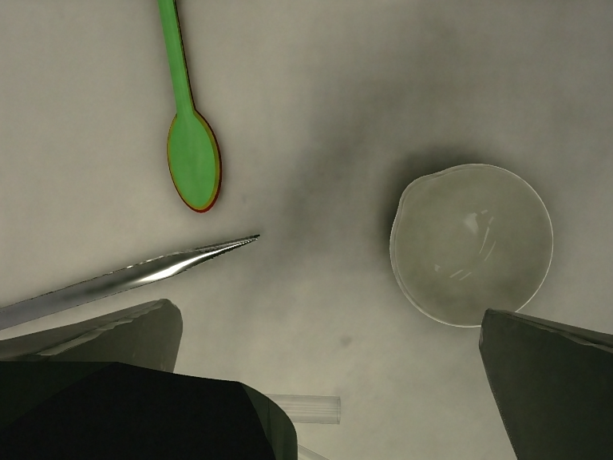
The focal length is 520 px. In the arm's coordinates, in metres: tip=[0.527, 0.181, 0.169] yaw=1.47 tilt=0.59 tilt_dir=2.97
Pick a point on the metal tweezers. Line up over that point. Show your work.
Metal tweezers: at (25, 315)
Going straight down, the gripper lands at: (310, 245)
Error right in the picture ≈ -0.124 m
Error up in the picture ≈ -0.029 m
Picture right, in the arm's axes = (cos(yaw), sin(yaw)) = (cos(1.47), sin(1.47)) = (0.101, 0.995)
Picture up, in the arm's axes = (-sin(yaw), cos(yaw)) = (-0.995, 0.101)
Move = error right × picture right + error up × picture up = -0.124 × (0.101, 0.995) + (-0.029) × (-0.995, 0.101) = (0.016, -0.126) m
New position = tip + move = (0.527, 0.181) + (0.016, -0.126) = (0.543, 0.055) m
Length of the move = √(0.016² + (-0.126)²) = 0.127 m
Lined up to begin with (within 0.02 m)? 0.127 ≥ 0.02, so no
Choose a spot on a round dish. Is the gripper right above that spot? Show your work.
Round dish: at (492, 234)
Going straight down, the gripper lands at: (310, 245)
Error right in the picture ≈ 0.080 m
Error up in the picture ≈ 0.004 m
Picture right, in the arm's axes = (cos(yaw), sin(yaw)) = (cos(1.47), sin(1.47)) = (0.101, 0.995)
Picture up, in the arm's axes = (-sin(yaw), cos(yaw)) = (-0.995, 0.101)
Move = error right × picture right + error up × picture up = 0.080 × (0.101, 0.995) + 0.004 × (-0.995, 0.101) = (0.004, 0.080) m
New position = tip + move = (0.527, 0.181) + (0.004, 0.080) = (0.531, 0.261) m
Length of the move = √(0.004² + 0.080²) = 0.080 m
Lined up (within 0.02 m)? 0.080 ≥ 0.02, so no
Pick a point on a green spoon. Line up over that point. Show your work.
Green spoon: at (195, 159)
Going straight down, the gripper lands at: (310, 245)
Error right in the picture ≈ -0.048 m
Error up in the picture ≈ 0.037 m
Picture right, in the arm's axes = (cos(yaw), sin(yaw)) = (cos(1.47), sin(1.47)) = (0.101, 0.995)
Picture up, in the arm's axes = (-sin(yaw), cos(yaw)) = (-0.995, 0.101)
Move = error right × picture right + error up × picture up = -0.048 × (0.101, 0.995) + 0.037 × (-0.995, 0.101) = (-0.042, -0.044) m
New position = tip + move = (0.527, 0.181) + (-0.042, -0.044) = (0.485, 0.137) m
Length of the move = √((-0.042)² + (-0.044)²) = 0.061 m
Lined up to begin with (within 0.02 m)? 0.061 ≥ 0.02, so no
